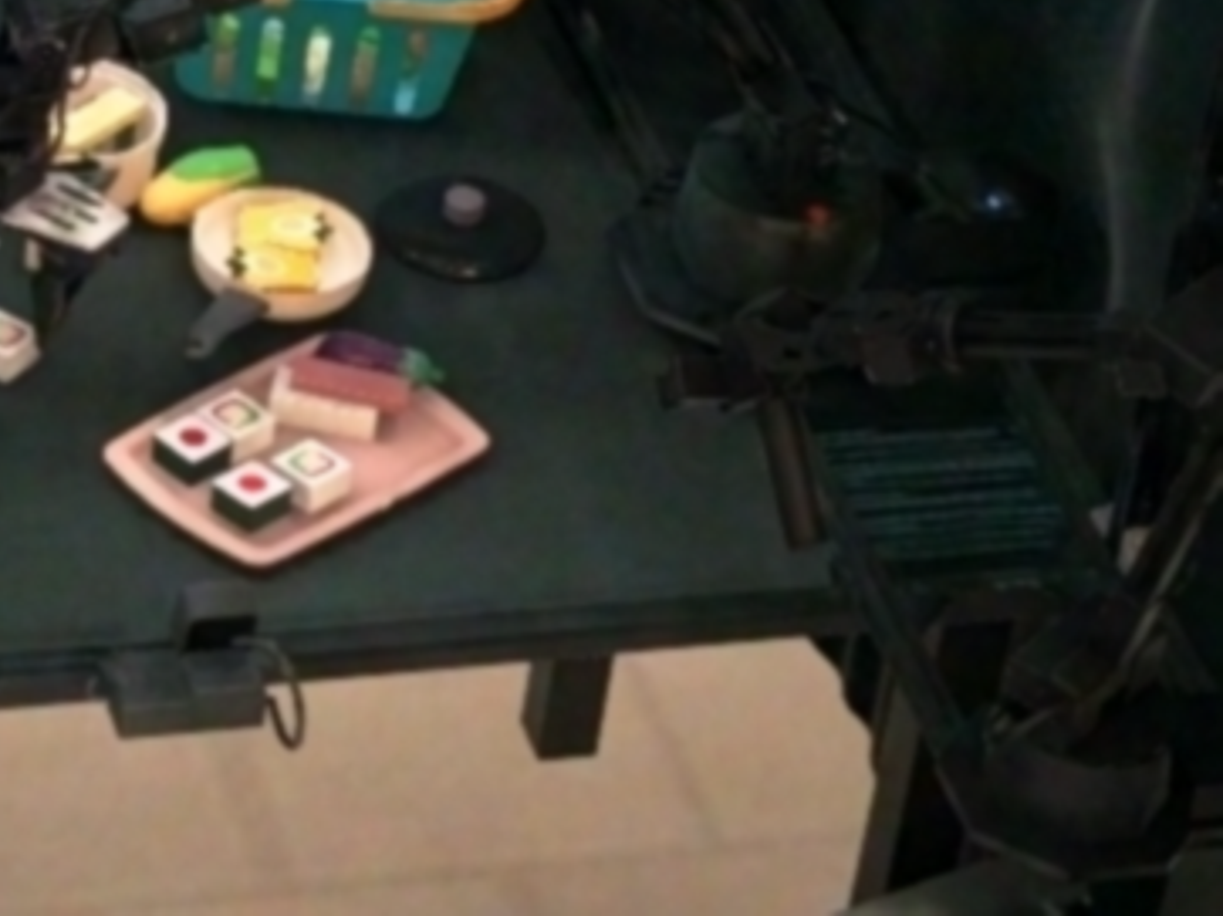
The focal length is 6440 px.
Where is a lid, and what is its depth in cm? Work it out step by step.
Position in the image: (430, 211)
Edges: (375, 228), (546, 228)
Size in the image = 546 − 375 = 171 px
Actual size ≈ 11.5 cm
Distance = focal length × actual size ÷ size in the image = 6440 × 11.5 ÷ 171 = 433.1 cm
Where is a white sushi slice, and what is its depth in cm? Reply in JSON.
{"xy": [231, 407], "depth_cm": 406.4}
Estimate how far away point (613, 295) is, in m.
4.244
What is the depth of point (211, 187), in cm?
424.3
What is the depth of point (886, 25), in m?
4.511
